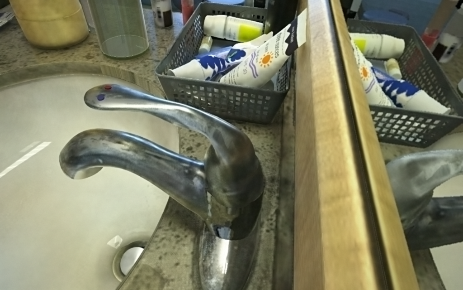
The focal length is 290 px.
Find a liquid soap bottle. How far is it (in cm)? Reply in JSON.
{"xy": [116, 23], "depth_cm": 40.0}
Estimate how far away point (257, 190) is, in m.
0.219
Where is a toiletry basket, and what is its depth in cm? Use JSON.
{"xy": [271, 107], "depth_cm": 32.6}
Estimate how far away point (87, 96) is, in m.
0.186
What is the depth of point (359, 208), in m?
0.110
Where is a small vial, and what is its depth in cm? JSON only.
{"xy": [205, 44], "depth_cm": 45.8}
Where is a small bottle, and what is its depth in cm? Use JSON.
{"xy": [162, 20], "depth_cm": 52.1}
